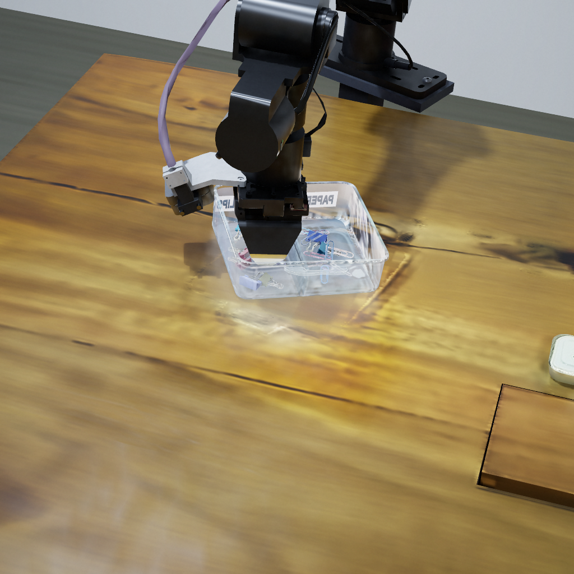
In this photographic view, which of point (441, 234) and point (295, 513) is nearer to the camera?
point (295, 513)

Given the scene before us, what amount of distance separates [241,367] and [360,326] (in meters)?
0.132

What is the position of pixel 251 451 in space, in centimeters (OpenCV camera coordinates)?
(-2.9, 13.5, 120.4)

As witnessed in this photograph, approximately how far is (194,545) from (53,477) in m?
0.132

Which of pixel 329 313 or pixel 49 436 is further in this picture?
pixel 329 313

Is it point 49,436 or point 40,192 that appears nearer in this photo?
point 49,436

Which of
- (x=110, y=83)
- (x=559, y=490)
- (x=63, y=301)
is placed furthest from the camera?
(x=110, y=83)

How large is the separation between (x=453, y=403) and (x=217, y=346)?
0.711 feet

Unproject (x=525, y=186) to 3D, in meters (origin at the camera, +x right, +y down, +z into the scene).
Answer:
(0.262, -0.111, 1.615)

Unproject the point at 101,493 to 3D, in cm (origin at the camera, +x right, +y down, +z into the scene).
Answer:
(-14.5, 16.1, 114.7)

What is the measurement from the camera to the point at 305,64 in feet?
4.261

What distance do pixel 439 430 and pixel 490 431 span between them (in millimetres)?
51

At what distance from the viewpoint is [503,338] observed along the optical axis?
136.9cm

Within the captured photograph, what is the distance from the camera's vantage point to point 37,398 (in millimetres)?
1238

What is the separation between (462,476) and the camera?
1200mm

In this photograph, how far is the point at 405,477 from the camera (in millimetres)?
1192

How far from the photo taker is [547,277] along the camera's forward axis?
1.463m

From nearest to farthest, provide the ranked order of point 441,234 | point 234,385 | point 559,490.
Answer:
point 559,490
point 234,385
point 441,234

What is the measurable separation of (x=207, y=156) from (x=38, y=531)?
1.430 feet

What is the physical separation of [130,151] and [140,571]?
63.9 cm

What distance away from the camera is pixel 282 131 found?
1.264 metres

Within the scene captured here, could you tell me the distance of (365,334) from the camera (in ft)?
4.445

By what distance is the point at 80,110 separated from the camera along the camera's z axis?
1.678 meters
